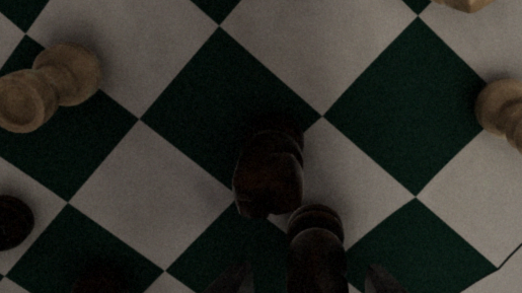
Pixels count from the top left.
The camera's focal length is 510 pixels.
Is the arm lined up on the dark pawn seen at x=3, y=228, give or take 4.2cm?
no

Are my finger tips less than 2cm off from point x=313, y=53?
no

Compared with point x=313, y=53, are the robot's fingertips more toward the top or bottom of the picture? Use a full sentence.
The robot's fingertips are nearer the bottom of the picture than point x=313, y=53.

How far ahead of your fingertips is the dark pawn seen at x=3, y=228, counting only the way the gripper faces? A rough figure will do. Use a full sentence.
The along-axis distance from the fingertips to the dark pawn seen at x=3, y=228 works out to 0.01m.

